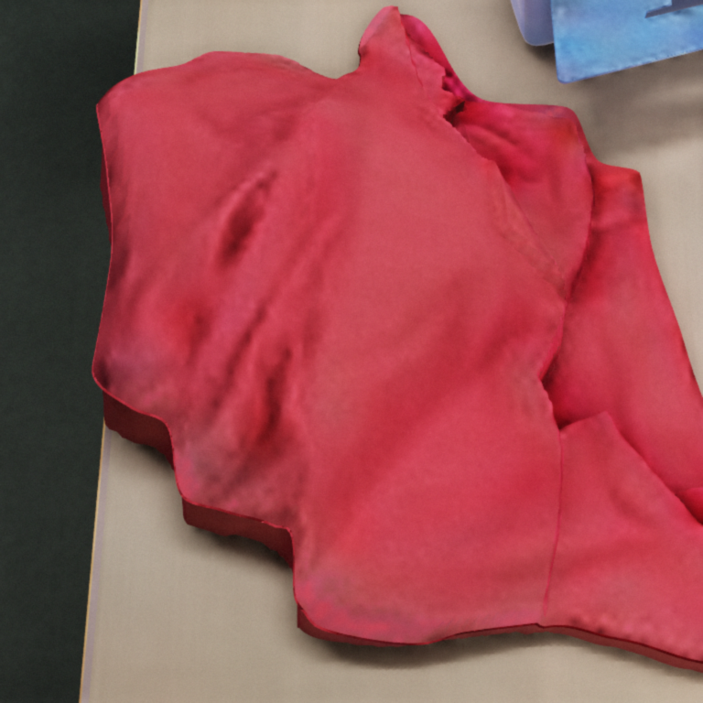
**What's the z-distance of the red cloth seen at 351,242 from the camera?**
Approximately 0.509 metres.

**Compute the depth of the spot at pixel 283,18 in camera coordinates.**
Approximately 0.627 metres.

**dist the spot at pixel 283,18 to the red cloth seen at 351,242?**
Approximately 0.164 metres.

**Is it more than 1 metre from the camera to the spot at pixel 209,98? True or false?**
False.

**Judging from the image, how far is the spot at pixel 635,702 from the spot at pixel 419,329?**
Approximately 0.155 metres.

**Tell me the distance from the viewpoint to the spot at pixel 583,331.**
Approximately 0.542 metres.

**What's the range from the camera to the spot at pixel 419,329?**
Approximately 0.504 metres.

